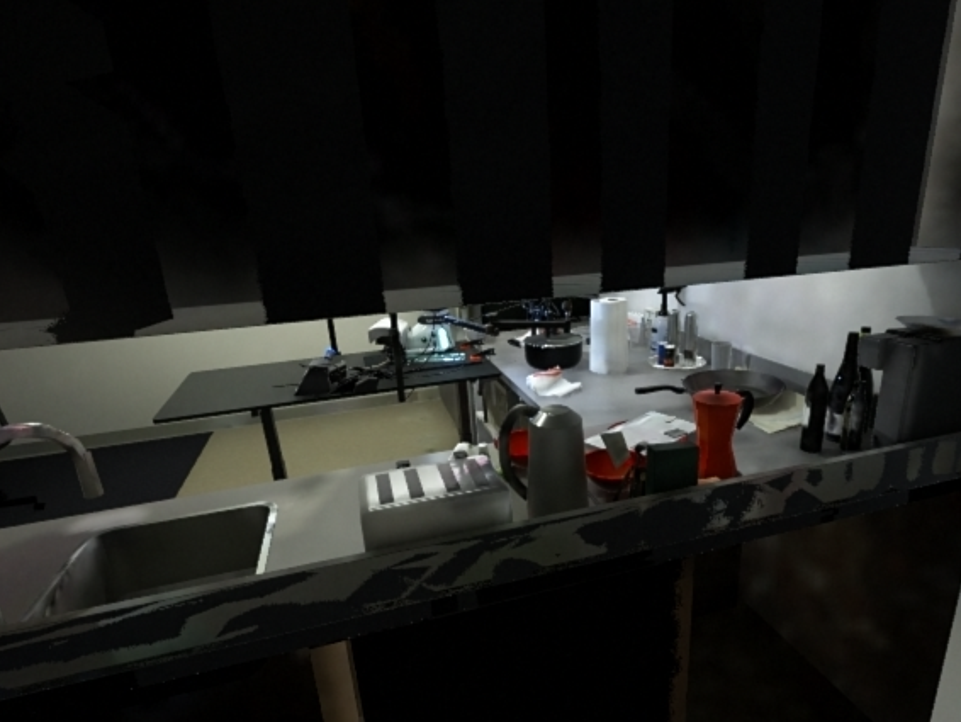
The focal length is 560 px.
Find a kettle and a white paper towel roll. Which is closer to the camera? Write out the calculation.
Kettle: at (561, 423), depth ≈ 109.1 cm
White paper towel roll: at (605, 318), depth ≈ 212.9 cm
Depths: 109.1 < 212.9
Closer to the camera: kettle
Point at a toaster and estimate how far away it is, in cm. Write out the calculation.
Position in the image: (464, 493)
Endpoints: (360, 510), (504, 482)
Apparent size = √((504 - 360)² + (510 - 482)²) = 147 px
Physical size ≈ 25.1 cm
Distance from the camera = focal length × physical size / apparent size = 560 × 25.1 / 147 = 95.6 cm
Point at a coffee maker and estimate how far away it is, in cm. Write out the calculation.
Position in the image: (936, 364)
Endpoints: (917, 331), (933, 436)
Apparent size = √((933 - 917)² + (436 - 331)²) = 106 px
Physical size ≈ 23.7 cm
Distance from the camera = focal length × physical size / apparent size = 560 × 23.7 / 106 = 125.2 cm
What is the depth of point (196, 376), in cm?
231.2
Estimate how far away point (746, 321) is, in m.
2.03
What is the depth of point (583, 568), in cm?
108.9
